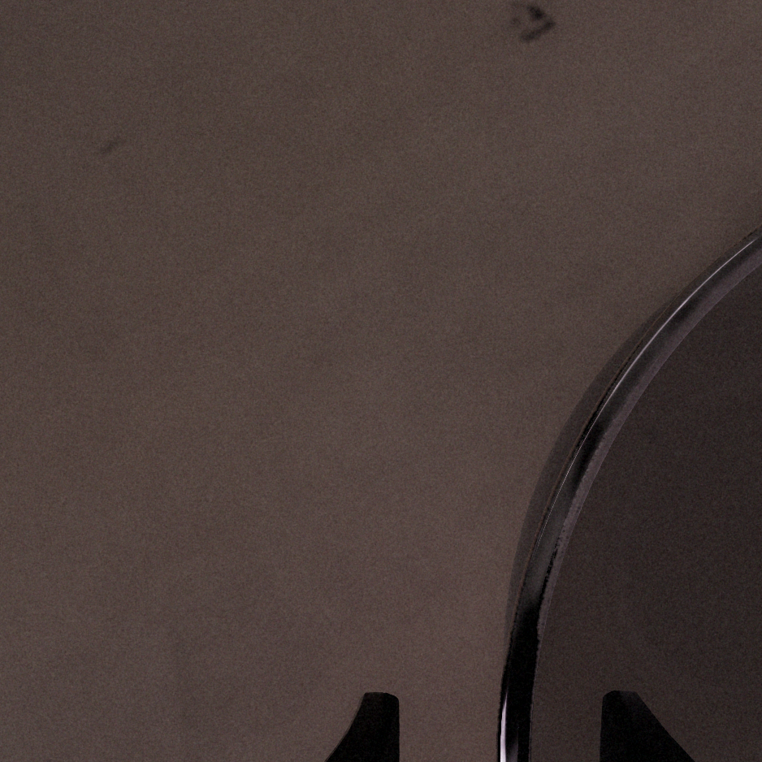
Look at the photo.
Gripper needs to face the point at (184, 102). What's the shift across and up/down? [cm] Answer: Just 7.5 cm left and 12.5 cm up.
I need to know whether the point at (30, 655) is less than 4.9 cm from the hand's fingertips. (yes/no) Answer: no
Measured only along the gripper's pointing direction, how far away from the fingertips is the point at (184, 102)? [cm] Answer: About 5.9 cm along the axis.
